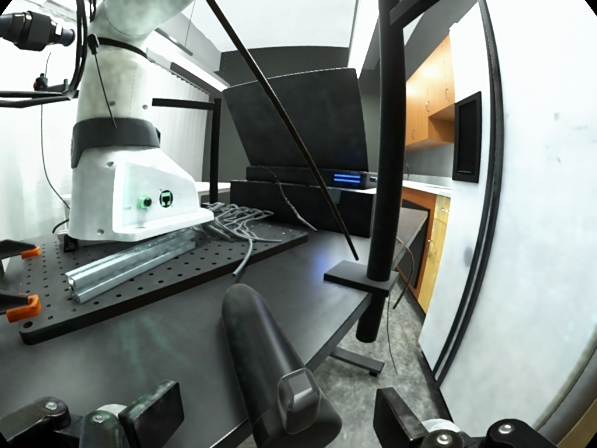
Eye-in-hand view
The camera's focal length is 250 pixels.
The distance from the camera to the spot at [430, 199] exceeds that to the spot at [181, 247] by 120.3 cm.
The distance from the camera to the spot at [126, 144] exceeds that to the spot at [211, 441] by 14.2 cm.
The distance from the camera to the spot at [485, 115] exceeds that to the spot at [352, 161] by 12.0 cm.
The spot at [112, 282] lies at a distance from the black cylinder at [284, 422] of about 22.5 cm.
